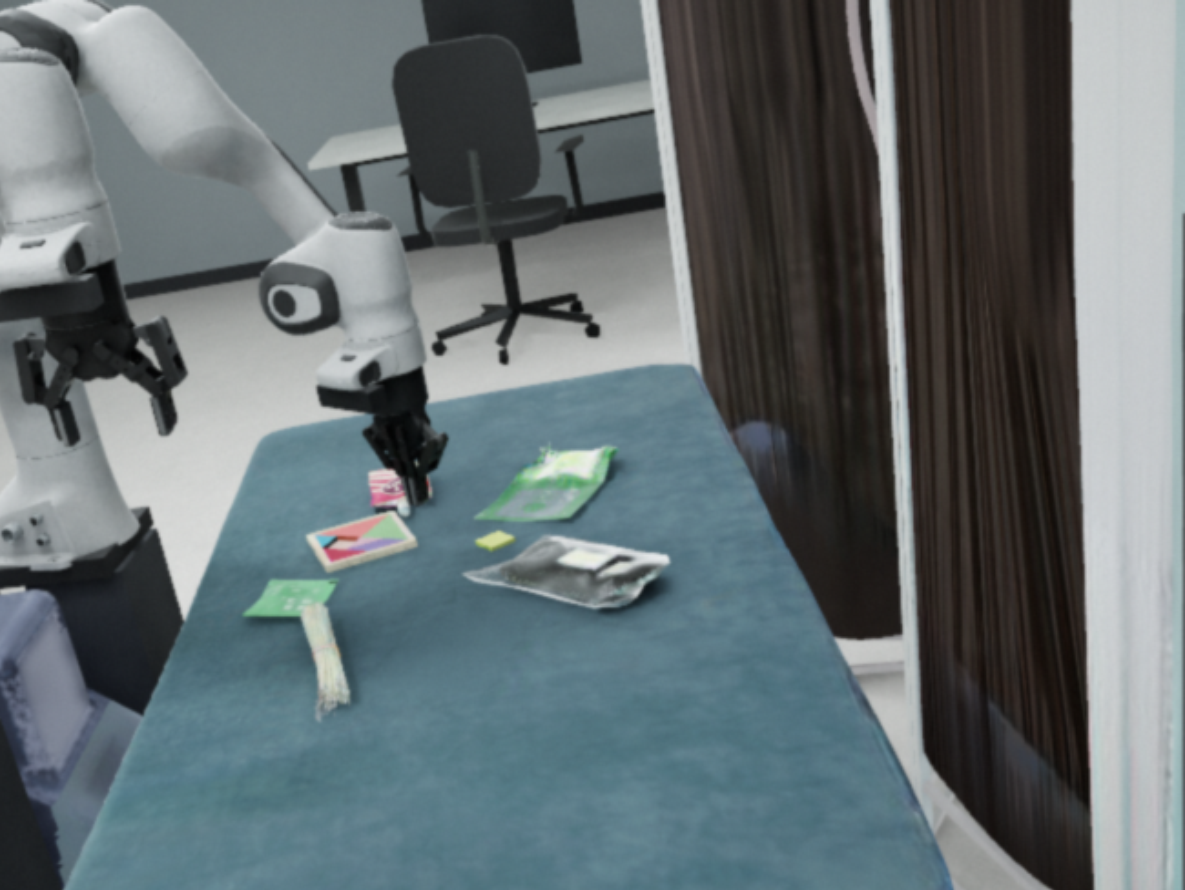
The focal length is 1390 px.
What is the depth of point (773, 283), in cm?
227.9
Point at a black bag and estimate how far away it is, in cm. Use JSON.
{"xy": [546, 562], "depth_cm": 154.5}
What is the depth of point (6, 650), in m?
1.594
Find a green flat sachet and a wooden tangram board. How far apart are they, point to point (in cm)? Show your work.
Green flat sachet: at (285, 591), depth ≈ 163.9 cm
Wooden tangram board: at (361, 558), depth ≈ 170.2 cm
Difference across the image ≈ 9.2 cm
Depth difference = 170.2 - 163.9 = 6.3 cm
Straight-line distance = √(difference across the image² + depth difference²) = √(9.2² + 6.3²) = 11.2 cm
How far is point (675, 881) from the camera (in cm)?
104.5
